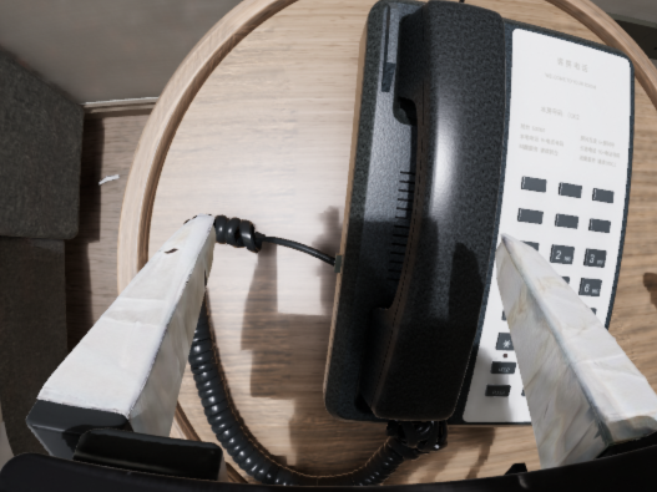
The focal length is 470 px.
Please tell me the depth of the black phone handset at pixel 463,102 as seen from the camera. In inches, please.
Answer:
About 6.9 in.
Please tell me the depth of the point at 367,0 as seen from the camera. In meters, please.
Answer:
It's roughly 0.262 m from the lens.
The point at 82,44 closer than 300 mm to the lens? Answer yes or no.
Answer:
no
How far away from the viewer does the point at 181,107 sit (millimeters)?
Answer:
251 mm, roughly.
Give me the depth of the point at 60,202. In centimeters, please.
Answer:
The camera is 62.8 cm from the point at 60,202.
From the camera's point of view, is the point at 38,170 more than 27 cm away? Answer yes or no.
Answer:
yes
